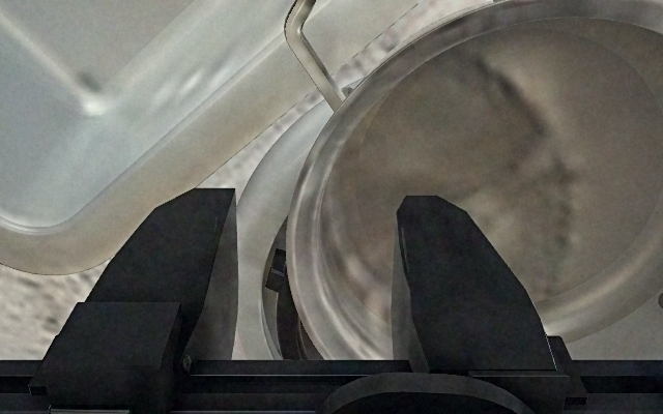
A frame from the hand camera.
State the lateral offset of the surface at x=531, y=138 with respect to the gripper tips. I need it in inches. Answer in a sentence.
The lateral move that lines the hand up with the surface at x=531, y=138 is 1.9 inches to the right.

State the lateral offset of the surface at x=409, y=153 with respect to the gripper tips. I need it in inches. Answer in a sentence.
The lateral move that lines the hand up with the surface at x=409, y=153 is 0.8 inches to the right.

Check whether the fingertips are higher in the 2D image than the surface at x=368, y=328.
Yes.

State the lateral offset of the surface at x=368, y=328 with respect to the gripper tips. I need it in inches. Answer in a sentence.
The lateral move that lines the hand up with the surface at x=368, y=328 is 0.5 inches to the right.

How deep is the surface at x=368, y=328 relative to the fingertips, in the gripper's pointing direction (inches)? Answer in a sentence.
Along the gripper's pointing direction, the surface at x=368, y=328 lies ahead of the fingertips by 0.5 inches.

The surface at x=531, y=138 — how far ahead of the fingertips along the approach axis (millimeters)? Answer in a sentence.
The forward distance from the fingertips along the gripper's pointing direction to the surface at x=531, y=138 is 29 millimeters.

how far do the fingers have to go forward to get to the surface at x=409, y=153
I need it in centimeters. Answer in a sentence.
Only counting the approach direction, the surface at x=409, y=153 is forward of the fingertip plane by 2.9 centimeters.

